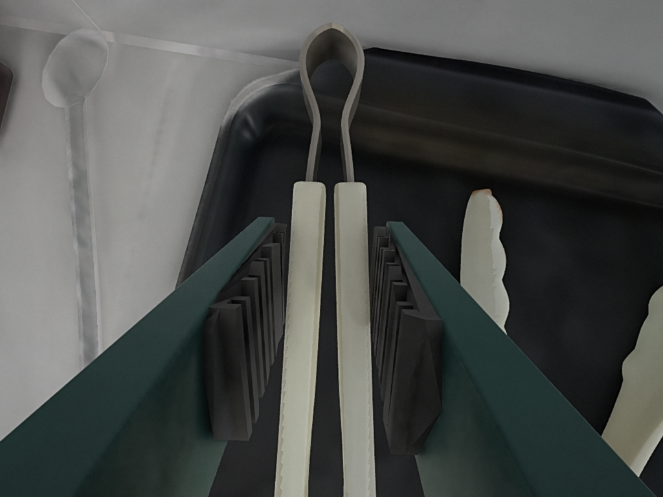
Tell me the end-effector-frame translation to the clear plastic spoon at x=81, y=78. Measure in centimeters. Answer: 14 cm left, then 6 cm up, then 12 cm forward.
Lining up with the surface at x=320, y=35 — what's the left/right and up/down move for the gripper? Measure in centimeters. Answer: 0 cm left, then 6 cm up.
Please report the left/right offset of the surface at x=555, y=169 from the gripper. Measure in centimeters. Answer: 12 cm right.
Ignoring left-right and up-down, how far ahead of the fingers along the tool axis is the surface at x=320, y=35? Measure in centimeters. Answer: 3 cm.
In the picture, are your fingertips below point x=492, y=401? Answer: No.
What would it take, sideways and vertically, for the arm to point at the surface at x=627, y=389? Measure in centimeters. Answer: 15 cm right, then 9 cm down.
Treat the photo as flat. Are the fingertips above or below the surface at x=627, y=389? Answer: Above.
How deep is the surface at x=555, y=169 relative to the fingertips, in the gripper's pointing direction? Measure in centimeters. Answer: 10 cm.
